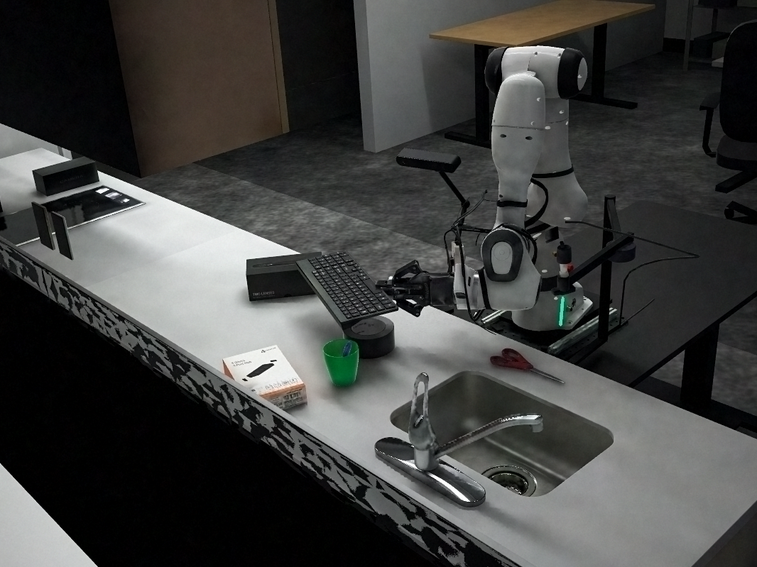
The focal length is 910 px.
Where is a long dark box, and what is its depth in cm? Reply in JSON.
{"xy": [55, 179], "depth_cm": 322.8}
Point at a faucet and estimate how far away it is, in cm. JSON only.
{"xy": [422, 463], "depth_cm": 161.3}
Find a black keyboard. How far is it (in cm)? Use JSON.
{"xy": [344, 286], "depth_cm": 205.3}
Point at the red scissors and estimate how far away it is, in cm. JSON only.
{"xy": [523, 363], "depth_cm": 193.9}
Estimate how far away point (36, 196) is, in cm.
324.1
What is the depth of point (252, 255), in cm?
260.6
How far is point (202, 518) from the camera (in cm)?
223.6
